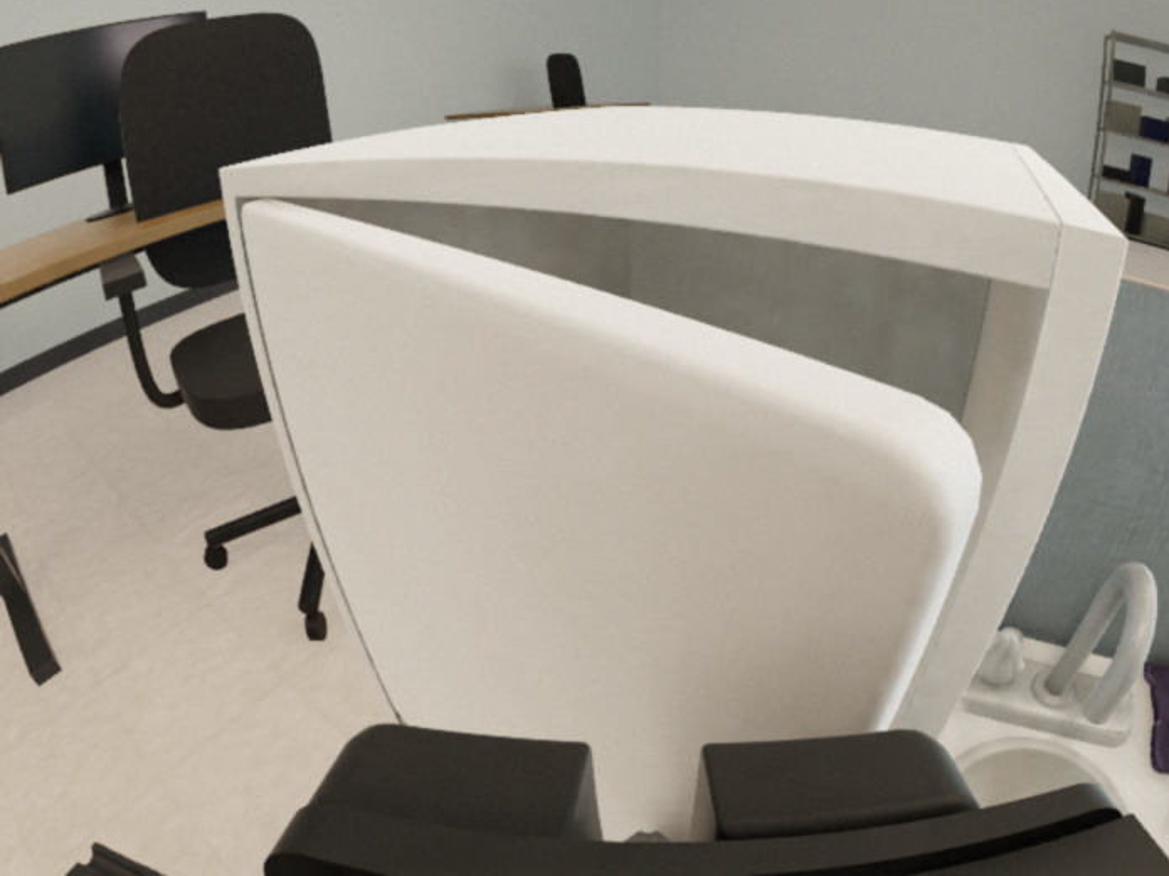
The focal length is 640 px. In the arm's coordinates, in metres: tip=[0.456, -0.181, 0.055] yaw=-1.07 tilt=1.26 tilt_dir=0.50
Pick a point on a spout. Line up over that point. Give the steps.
Spout: pixel (1139, 577)
Going straight down, the gripper lands: below the image
Gap right in the image ≈ 0.280 m
Gap up in the image ≈ 0.142 m
Image right, in the arm's axes = (cos(yaw), sin(yaw)) = (cos(-1.07), sin(-1.07)) = (0.480, -0.877)
Image up, in the arm's axes = (-sin(yaw), cos(yaw)) = (0.877, 0.480)
Move = gap right × image right + gap up × image up = 0.280 × (0.480, -0.877) + 0.142 × (0.877, 0.480) = (0.259, -0.177) m
Target = tip + move = (0.456, -0.181) + (0.259, -0.177) = (0.715, -0.358) m
Length of the move = √(0.259² + (-0.177)²) = 0.314 m
Lined up before the move (within 0.02 m)? 0.314 ≥ 0.02, so no
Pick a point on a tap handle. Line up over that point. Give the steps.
Tap handle: pixel (993, 673)
Going straight down, the gripper lands: below the image
Gap right in the image ≈ 0.248 m
Gap up in the image ≈ 0.191 m
Image right, in the arm's axes = (cos(yaw), sin(yaw)) = (cos(-1.07), sin(-1.07)) = (0.480, -0.877)
Image up, in the arm's axes = (-sin(yaw), cos(yaw)) = (0.877, 0.480)
Move = gap right × image right + gap up × image up = 0.248 × (0.480, -0.877) + 0.191 × (0.877, 0.480) = (0.287, -0.126) m
Target = tip + move = (0.456, -0.181) + (0.287, -0.126) = (0.743, -0.307) m
Length of the move = √(0.287² + (-0.126)²) = 0.313 m
Lined up before the move (within 0.02 m)? 0.313 ≥ 0.02, so no
